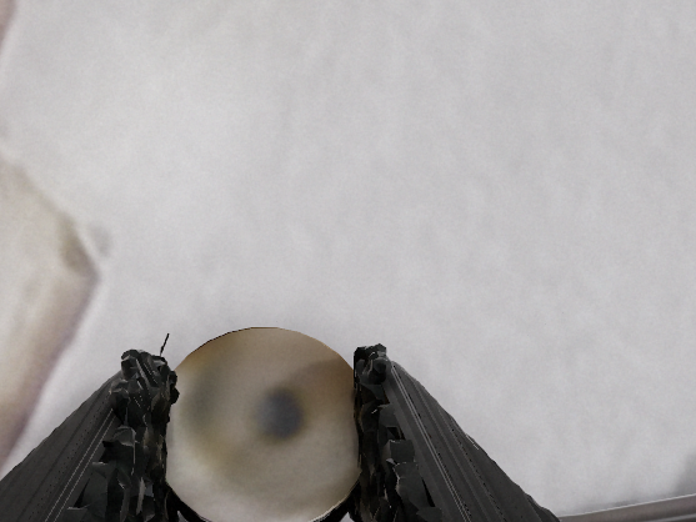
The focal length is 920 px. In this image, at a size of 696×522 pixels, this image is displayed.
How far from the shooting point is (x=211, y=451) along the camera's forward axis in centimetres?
9.4

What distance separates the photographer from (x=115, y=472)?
0.067 metres

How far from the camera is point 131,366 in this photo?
3.25 inches

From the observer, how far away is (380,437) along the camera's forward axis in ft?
0.256

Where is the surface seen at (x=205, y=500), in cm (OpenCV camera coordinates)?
(-1.5, 2.5, 9.1)

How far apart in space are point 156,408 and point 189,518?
0.017 metres

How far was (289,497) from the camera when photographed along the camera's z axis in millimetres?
92

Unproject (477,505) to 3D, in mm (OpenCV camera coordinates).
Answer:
(9, 17, 62)

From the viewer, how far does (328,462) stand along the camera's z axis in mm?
94

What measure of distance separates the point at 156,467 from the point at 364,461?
20mm

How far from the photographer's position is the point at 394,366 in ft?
0.304

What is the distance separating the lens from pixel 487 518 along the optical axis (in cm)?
6.0

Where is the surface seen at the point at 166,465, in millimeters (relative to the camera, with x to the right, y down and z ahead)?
(-19, 21, 93)

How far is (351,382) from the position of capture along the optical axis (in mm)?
99

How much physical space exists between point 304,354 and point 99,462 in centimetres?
3.6
